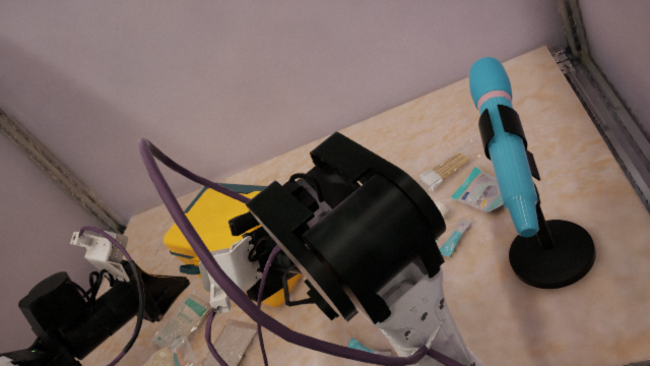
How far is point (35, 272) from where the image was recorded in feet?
4.039

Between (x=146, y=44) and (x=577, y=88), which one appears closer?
(x=577, y=88)

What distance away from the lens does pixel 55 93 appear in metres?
1.246

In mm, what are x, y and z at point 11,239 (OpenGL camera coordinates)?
(-695, -125, -1207)

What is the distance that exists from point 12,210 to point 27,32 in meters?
0.399

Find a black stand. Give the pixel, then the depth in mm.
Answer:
[565, 249], 725 mm

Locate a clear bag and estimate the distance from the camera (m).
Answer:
(190, 311), 1.042 m

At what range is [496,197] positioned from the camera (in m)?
0.866

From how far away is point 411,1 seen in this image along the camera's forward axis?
1.069m

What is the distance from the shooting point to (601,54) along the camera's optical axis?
1002mm

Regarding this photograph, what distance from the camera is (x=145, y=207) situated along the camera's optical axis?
146.8 centimetres

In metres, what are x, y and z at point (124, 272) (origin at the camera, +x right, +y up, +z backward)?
(-0.294, -0.132, -0.797)

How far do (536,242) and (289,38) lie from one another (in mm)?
651

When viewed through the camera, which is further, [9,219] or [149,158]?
[9,219]

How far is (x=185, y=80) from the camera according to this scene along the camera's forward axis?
3.968ft

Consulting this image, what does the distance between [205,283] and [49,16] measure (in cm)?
78.1

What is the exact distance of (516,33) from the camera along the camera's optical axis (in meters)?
1.100

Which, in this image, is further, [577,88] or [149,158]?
[577,88]

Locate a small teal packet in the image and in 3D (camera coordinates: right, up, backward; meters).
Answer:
(443, 250), at (0.185, -0.105, -0.849)

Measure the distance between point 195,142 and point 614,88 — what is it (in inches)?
35.78
